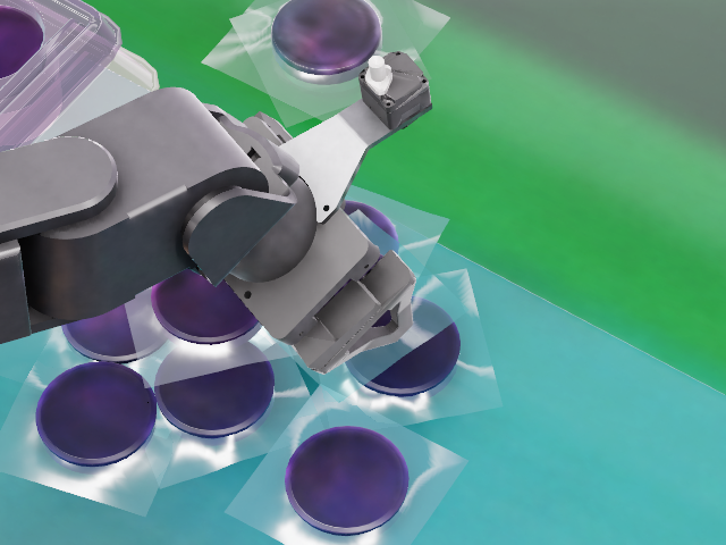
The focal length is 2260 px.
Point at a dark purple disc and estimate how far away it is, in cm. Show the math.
Location: (110, 407)
Edges: (13, 402), (172, 451)
Size in pixels = sqrt((172 - 13)^2 + (451 - 402)^2) = 166 px
True size: about 8.9 cm
Depth = focal length * true size / size in pixels = 2260 * 8.9 / 166 = 121.2 cm
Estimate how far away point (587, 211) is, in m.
1.246
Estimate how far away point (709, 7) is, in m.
1.331
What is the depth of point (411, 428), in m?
1.166
